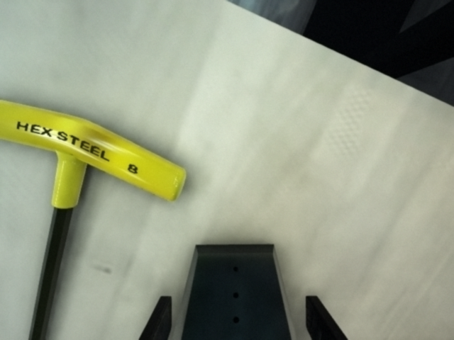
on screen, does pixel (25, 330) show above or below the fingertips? below
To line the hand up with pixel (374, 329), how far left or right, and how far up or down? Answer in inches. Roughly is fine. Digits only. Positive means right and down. (4, 1)
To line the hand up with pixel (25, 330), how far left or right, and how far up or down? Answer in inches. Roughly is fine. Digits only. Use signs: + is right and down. (-6, 1)
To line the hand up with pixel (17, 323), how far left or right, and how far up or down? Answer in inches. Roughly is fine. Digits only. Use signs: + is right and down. (-7, 1)
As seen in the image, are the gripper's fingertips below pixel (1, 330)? no
